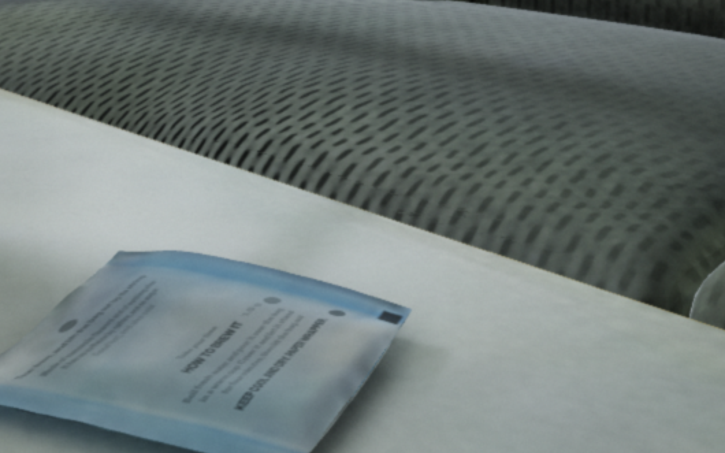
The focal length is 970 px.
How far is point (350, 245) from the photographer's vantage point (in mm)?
274

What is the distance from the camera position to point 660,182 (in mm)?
413

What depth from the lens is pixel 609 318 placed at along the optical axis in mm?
235

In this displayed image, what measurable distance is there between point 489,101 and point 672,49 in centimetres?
25.2

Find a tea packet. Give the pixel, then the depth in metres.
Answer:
[166,323], 0.203 metres

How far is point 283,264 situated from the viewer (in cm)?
25.7

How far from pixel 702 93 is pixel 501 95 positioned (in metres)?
0.131

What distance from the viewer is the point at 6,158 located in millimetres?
342

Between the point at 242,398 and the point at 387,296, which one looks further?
the point at 387,296

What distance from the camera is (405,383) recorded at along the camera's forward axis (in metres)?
0.197

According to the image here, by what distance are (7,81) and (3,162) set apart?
337 millimetres

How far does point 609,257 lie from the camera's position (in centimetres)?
36.4

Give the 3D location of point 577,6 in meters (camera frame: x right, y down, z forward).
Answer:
(0.191, -0.195, 0.861)

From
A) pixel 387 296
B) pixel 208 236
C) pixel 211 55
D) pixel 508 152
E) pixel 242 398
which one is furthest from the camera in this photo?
pixel 211 55

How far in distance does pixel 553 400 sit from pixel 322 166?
0.913ft

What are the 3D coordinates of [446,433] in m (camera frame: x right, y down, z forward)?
(0.015, 0.038, 0.180)

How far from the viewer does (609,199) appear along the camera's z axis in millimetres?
400

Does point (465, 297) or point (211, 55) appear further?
point (211, 55)
